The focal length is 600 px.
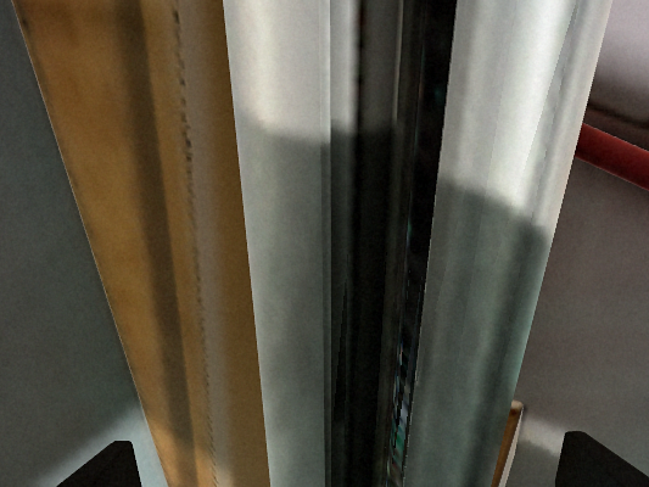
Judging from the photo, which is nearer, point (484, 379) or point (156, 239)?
point (484, 379)

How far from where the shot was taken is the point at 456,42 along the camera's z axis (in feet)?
0.170

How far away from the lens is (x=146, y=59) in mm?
107

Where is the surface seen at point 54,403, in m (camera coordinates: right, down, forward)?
(-0.065, 0.039, 0.148)

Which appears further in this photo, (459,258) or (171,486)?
(171,486)

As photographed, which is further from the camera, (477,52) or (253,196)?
(253,196)

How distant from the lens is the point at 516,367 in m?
0.074

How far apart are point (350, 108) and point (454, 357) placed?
1.23 inches

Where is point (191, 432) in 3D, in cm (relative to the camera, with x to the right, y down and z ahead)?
(-3.7, 5.3, 17.0)

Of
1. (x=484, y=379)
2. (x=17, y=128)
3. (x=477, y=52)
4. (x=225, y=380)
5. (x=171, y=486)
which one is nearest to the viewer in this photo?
(x=477, y=52)

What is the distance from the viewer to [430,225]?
0.067m

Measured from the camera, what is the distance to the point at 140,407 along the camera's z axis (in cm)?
17.8

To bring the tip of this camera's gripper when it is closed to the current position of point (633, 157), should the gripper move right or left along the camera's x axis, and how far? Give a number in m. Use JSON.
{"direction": "right", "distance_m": 0.063}

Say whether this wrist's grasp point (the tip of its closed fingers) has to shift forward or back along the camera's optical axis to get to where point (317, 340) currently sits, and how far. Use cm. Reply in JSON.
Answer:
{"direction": "back", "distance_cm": 2.6}

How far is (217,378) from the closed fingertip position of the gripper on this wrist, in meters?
0.053

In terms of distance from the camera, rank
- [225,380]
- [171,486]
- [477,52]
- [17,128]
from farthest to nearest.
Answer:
[171,486], [225,380], [17,128], [477,52]

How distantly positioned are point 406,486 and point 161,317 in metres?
0.079

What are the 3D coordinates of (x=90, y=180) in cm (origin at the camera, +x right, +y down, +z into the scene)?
(-5.0, -1.3, 13.2)

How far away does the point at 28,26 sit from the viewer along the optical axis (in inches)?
4.58

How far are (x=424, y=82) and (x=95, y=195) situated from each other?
95mm

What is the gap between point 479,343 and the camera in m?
0.069

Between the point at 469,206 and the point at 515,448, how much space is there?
0.176 m

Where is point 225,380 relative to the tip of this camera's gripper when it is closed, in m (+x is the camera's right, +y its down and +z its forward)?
(-0.029, -0.005, 0.041)

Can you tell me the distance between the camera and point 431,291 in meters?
0.067

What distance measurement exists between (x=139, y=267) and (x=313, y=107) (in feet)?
0.297

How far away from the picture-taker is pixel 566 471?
0.102 m
